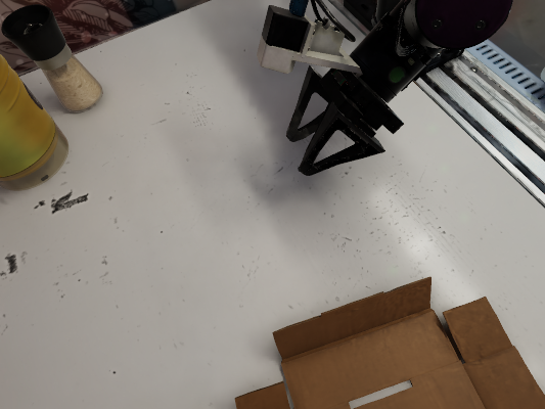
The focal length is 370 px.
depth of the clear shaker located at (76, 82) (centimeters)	51
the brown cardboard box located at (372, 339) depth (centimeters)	36
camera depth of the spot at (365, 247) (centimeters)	40
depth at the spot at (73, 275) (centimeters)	42
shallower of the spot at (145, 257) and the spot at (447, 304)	spot at (447, 304)
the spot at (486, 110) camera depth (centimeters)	47
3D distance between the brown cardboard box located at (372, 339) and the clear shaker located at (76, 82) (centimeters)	49
